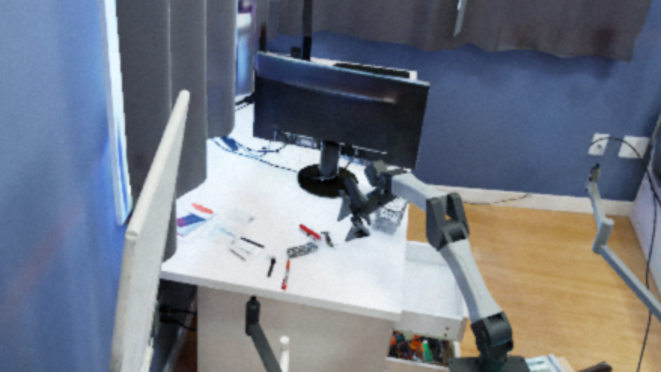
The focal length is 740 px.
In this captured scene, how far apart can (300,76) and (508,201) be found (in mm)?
1801

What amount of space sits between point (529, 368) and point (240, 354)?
2.920 feet

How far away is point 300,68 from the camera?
7.637ft

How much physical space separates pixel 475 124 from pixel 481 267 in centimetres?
67.3

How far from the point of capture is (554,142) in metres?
3.605

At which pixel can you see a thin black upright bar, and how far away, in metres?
(306, 36), 2.472 metres

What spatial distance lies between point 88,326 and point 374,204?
0.852 metres

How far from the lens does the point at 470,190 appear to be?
12.308 feet

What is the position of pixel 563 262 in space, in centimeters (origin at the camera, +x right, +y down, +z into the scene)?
(105.9, 34.5, 348.9)

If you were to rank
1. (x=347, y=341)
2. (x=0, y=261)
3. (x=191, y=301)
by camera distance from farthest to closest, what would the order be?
(x=191, y=301) → (x=347, y=341) → (x=0, y=261)

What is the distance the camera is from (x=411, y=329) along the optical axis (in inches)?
87.05

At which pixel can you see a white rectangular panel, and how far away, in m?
[133,297], 1.033 m

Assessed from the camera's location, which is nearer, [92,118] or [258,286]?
[92,118]

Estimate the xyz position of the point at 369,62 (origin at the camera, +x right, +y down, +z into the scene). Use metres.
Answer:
(0.178, -0.566, 3.365)

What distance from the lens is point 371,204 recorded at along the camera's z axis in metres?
2.143

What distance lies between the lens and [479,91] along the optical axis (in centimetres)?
344.8

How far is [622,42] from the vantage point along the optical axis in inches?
127.31

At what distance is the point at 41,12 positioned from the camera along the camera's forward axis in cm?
125.2

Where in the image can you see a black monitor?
(371,115)

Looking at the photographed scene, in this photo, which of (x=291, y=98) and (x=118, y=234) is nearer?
(x=118, y=234)
